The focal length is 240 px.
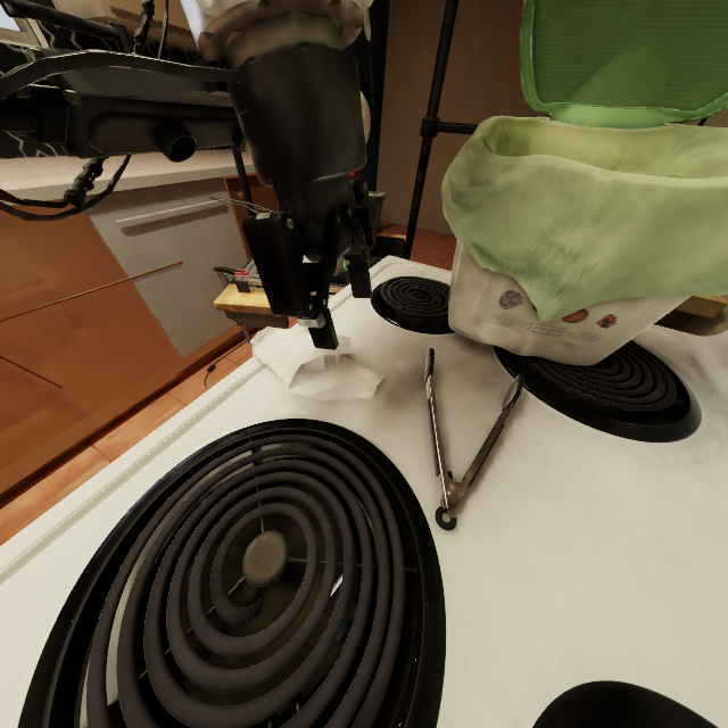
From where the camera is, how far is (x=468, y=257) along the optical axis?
28.3 cm

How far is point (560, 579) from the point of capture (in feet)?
0.57

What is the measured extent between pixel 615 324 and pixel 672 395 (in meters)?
0.13

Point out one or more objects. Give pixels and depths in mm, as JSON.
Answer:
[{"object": "white tissue paper", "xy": [330, 367], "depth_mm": 304}, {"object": "large coil stove burner", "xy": [259, 565], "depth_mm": 164}]

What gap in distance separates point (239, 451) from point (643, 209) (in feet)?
1.25

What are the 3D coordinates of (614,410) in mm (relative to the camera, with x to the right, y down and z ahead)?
(319, 59, 305)

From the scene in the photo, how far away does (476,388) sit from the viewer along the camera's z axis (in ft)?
0.98

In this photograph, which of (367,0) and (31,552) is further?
(31,552)

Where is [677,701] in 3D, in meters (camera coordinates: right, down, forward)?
(0.181, 0.195, 0.139)

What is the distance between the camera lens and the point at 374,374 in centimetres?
29.6

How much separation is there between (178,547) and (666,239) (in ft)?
1.43

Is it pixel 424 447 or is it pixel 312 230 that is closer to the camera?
pixel 312 230

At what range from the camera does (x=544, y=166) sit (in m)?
0.19

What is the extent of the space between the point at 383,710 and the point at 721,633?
0.23m

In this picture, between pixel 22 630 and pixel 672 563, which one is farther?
pixel 672 563

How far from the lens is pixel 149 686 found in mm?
140

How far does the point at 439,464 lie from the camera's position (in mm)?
214

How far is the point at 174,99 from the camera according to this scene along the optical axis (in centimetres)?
13.4
